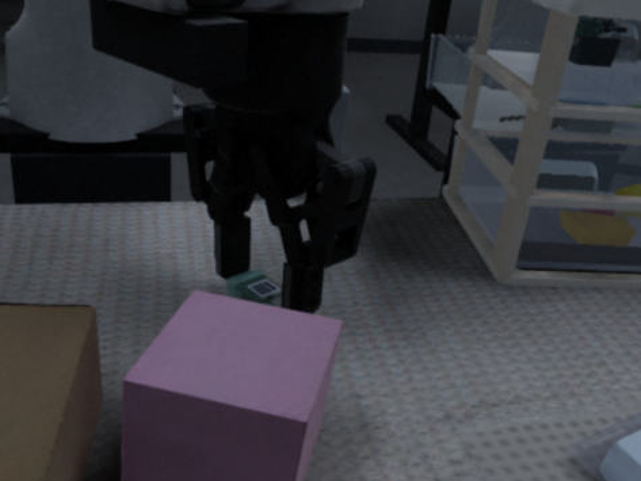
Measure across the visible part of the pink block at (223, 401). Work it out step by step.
True size ≈ 8.2 cm
Edges: (122, 380), (320, 421)
Size in the image = sqrt((320 - 122)^2 + (421 - 380)^2) = 202 px
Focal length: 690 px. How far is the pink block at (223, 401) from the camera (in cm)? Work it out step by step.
Distance = focal length * true size / size in the image = 690 * 8.2 / 202 = 28.0 cm
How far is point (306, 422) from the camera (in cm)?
24.7
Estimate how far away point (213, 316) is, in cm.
29.8
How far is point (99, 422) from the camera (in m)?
0.331
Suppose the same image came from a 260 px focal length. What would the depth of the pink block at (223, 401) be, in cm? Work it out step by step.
Distance = focal length * true size / size in the image = 260 * 8.2 / 202 = 10.6 cm
